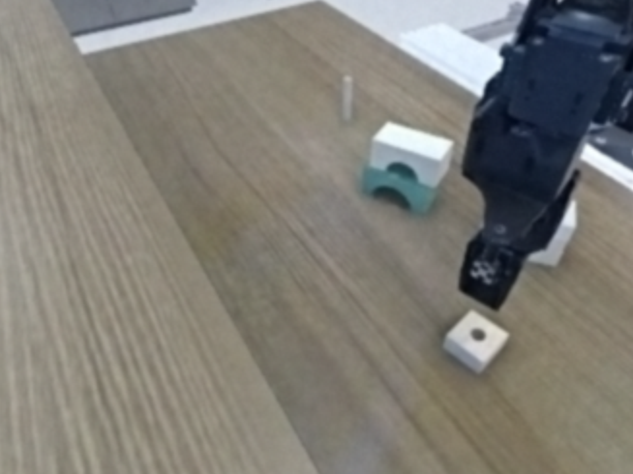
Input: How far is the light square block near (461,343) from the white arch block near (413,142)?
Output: 170 millimeters
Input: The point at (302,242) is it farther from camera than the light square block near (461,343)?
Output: yep
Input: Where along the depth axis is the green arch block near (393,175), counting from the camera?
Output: 394 millimeters
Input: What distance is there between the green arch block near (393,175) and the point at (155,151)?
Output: 250 millimeters
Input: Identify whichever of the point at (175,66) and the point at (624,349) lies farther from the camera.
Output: the point at (175,66)
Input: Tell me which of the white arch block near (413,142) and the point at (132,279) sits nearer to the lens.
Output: the point at (132,279)
